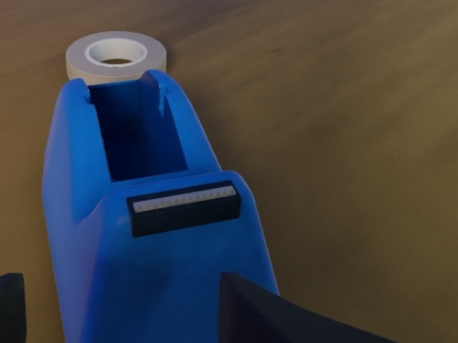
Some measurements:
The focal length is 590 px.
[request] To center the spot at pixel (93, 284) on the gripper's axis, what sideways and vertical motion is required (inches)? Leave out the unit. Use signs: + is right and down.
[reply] -0.3, 0.5
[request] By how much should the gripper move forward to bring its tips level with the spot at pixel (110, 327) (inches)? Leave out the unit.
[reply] 1.0
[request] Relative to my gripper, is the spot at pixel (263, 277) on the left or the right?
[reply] right
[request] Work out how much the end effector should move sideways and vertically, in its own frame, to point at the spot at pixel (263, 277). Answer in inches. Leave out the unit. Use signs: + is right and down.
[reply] 1.3, 0.6
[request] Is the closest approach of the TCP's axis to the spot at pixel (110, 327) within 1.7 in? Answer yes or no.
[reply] yes
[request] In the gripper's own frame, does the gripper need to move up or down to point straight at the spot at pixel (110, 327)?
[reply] down
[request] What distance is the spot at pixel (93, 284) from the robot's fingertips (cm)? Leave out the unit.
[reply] 3.0
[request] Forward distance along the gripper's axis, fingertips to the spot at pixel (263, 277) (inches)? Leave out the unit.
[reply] 1.4
